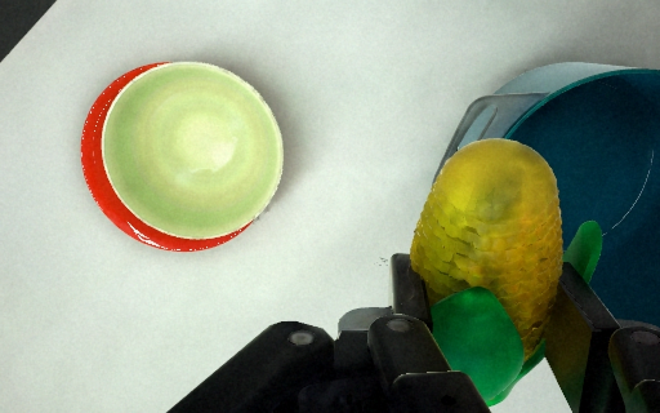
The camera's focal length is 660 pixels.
Determine if the small pale green bowl near [197, 141] is positioned left of the end effector. (yes/no)
=> yes
Approach-axis distance from fingertips to the small pale green bowl near [197, 141], please. Measure in cm. Leave out the unit.
=> 16.1
